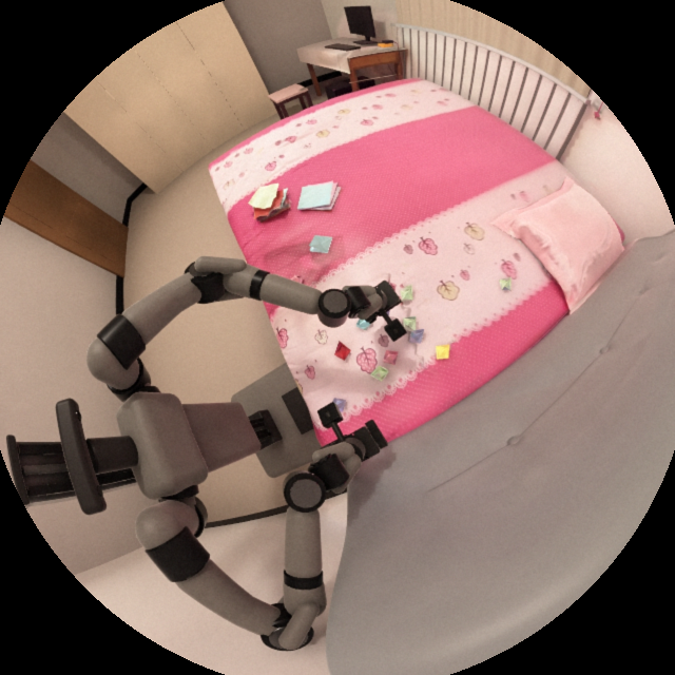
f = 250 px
Between pixel (528, 352) and the light blue paper sheet near (313, 199), which is nearer the lens?
pixel (528, 352)
What depth does the camera see the pink pillow near (587, 235) at? [millimeters] Just the number.
528
Please report the distance between the lens and the pale green paper sheet near (262, 197). [millimeters] Just the number.
933
Camera distance of pixel (243, 302)? [millimeters] Just the number.
1464
I need to know: is pixel (174, 310) over 190 millimetres from the camera? True or false?
True
Pixel (382, 561) — depth? [millimeters] Just the number.
244
Report the depth value at pixel (389, 589). [millimeters] Just the number.
184
